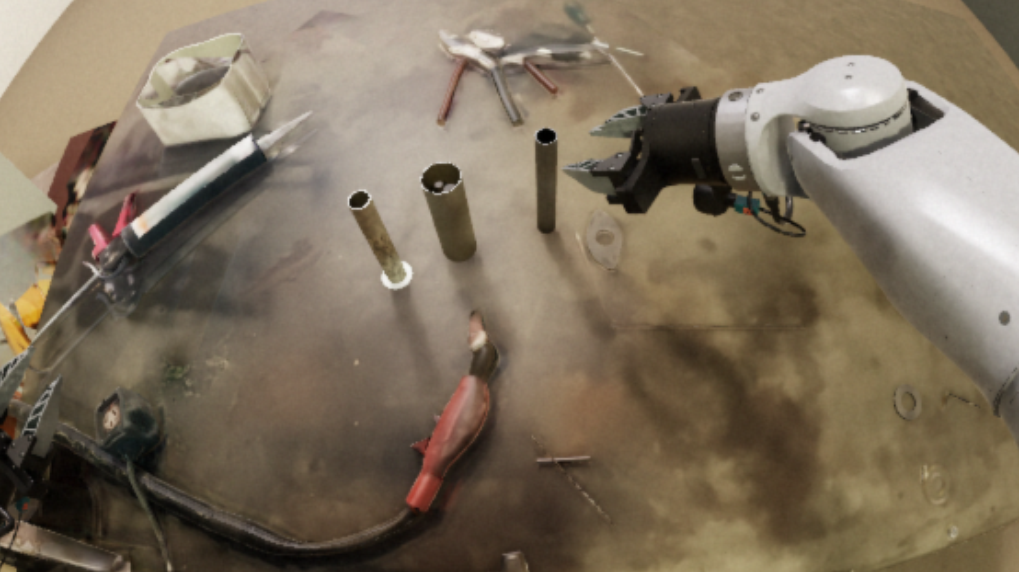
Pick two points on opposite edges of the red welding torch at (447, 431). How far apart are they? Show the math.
Real size ≈ 18.5 cm
Opposite edges: (414, 507), (490, 337)
Size in pixels = sqrt((490 - 414)^2 + (507 - 337)^2) = 186 px
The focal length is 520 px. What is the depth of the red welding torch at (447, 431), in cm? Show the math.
Distance from the camera = focal length * real size / size in pixels = 520 * 18.5 / 186 = 51.7 cm
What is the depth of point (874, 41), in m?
0.789
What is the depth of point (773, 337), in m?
0.551
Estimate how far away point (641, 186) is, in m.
0.371
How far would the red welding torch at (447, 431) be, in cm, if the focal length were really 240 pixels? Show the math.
Distance from the camera = focal length * real size / size in pixels = 240 * 18.5 / 186 = 23.9 cm
